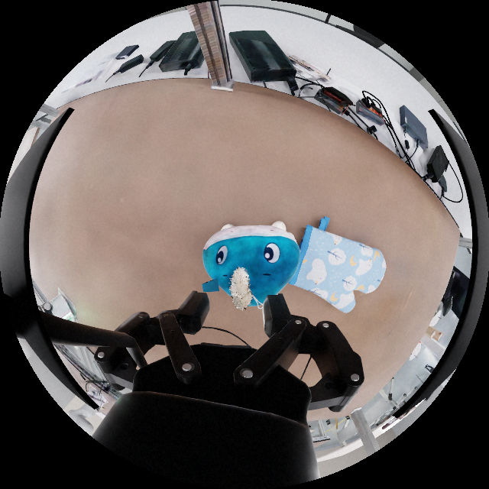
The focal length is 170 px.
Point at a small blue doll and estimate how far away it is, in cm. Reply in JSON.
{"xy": [233, 257], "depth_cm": 19.9}
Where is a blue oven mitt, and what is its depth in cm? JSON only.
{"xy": [356, 263], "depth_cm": 33.3}
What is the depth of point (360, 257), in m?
0.330
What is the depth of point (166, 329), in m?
0.085
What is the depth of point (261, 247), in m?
0.200
